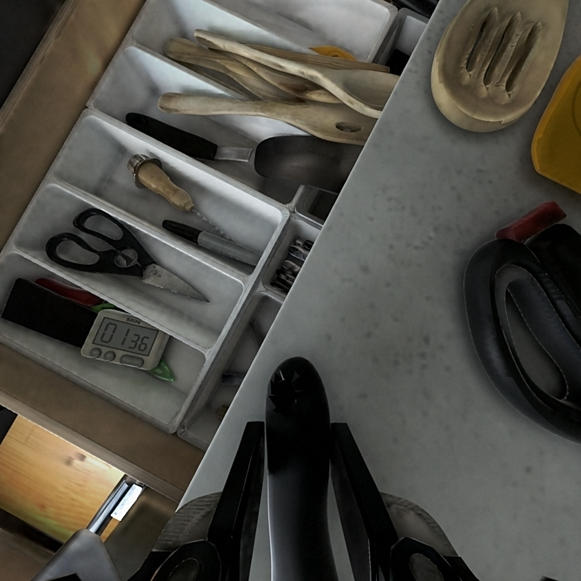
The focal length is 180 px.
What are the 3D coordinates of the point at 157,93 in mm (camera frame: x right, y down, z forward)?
(-192, -285, 266)

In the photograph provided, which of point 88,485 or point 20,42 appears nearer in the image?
point 20,42

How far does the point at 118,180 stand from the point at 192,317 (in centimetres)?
22.2

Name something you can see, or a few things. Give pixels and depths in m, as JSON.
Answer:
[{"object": "wooden stirring spoon", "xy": [358, 95], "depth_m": 0.182}, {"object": "wooden slotted spoon", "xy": [541, 24], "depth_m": 0.098}, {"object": "black scissors", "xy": [158, 278], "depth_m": 0.248}, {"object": "black slab", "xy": [36, 317], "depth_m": 0.229}, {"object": "black handled utensil", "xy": [306, 514], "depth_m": 0.064}]

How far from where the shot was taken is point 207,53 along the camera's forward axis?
241mm

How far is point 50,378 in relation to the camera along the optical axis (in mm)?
198

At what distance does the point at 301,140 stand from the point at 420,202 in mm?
185

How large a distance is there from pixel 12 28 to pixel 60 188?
13.1 cm

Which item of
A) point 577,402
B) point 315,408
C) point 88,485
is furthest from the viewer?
point 88,485

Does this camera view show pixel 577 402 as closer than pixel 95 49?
Yes

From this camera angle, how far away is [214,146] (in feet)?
0.820

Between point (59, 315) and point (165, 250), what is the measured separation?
148 mm

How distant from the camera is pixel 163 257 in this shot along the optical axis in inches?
10.15

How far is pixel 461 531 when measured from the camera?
95 millimetres

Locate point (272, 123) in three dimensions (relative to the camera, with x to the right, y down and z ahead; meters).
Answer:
(-0.023, -0.206, 0.227)

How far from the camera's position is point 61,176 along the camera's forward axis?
0.729 feet

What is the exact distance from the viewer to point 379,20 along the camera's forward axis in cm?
23.3

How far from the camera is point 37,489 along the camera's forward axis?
3.146ft
